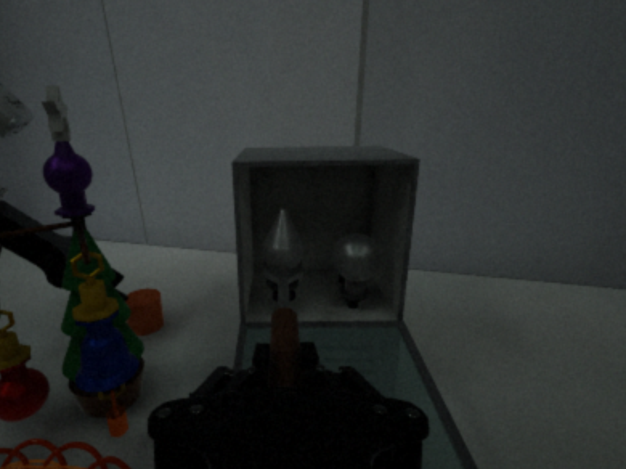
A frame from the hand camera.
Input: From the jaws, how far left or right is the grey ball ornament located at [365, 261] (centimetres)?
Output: Looks like 6.4 cm to the right.
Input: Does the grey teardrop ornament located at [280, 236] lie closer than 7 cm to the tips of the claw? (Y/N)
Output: N
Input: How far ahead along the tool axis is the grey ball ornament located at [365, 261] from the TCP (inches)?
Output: Something like 3.9 in.
